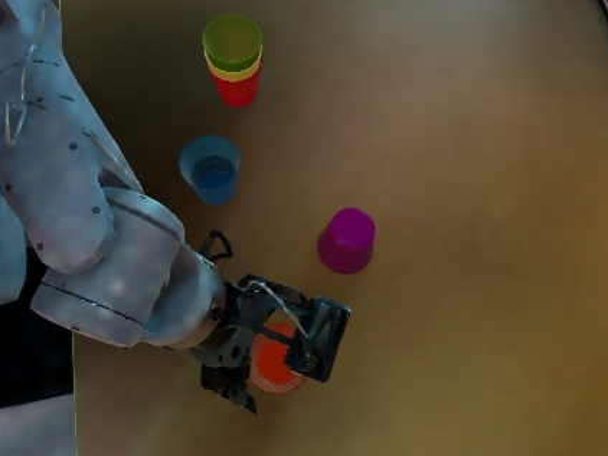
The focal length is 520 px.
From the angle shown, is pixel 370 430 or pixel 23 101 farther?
pixel 370 430

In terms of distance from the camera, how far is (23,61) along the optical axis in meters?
0.433

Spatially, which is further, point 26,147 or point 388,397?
point 388,397

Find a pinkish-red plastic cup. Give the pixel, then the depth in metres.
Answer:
(232, 95), 0.741 metres

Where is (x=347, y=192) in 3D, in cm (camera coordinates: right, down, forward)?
(6.3, -5.2, 74.6)

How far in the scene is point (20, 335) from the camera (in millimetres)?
1081

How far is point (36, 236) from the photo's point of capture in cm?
33.8

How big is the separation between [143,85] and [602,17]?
0.767 m

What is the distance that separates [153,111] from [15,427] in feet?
2.167

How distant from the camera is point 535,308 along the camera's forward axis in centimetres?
70.4

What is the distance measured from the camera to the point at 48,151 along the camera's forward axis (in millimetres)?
365

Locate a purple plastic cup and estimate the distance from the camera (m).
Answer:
[346,238], 0.636 m

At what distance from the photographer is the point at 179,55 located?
808 millimetres

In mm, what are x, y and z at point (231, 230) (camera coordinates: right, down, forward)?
(-101, 4, 719)

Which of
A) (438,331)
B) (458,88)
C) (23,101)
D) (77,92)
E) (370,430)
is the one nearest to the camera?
(23,101)

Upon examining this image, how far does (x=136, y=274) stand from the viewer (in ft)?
1.154

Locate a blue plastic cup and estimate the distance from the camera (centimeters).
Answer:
(215, 183), 69.7 centimeters

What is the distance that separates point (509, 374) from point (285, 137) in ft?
1.465

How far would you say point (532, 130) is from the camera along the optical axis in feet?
2.604

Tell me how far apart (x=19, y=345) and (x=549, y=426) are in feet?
3.240

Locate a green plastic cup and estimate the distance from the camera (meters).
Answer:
(238,48), 0.736 meters
